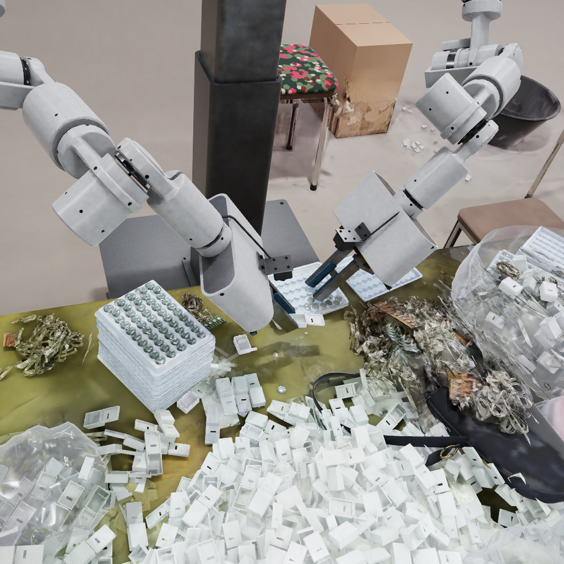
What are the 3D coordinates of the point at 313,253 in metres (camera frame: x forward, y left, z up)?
(1.648, -0.088, 0.081)

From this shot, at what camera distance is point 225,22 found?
988 millimetres

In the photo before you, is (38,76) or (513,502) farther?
(38,76)

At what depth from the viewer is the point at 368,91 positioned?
248.6 cm

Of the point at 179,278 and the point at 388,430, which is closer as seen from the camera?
the point at 388,430

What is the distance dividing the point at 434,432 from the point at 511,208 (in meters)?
1.076

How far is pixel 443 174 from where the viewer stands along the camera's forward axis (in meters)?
0.803

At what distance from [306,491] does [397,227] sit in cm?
37.5

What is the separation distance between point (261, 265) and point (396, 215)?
0.223 m

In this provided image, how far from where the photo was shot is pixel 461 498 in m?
0.686

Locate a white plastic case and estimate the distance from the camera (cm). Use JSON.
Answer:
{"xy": [304, 318], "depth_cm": 83.4}

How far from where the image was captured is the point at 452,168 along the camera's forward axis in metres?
0.798

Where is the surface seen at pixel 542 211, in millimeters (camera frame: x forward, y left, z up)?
(1649, -735, 199)

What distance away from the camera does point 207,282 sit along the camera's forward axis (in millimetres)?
661

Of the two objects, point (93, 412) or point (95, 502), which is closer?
point (95, 502)

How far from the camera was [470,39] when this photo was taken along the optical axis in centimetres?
98.6

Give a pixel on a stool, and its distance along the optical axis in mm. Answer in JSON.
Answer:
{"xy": [302, 69], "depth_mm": 2033}

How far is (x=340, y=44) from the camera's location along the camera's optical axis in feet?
7.949

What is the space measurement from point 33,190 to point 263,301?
169.5cm
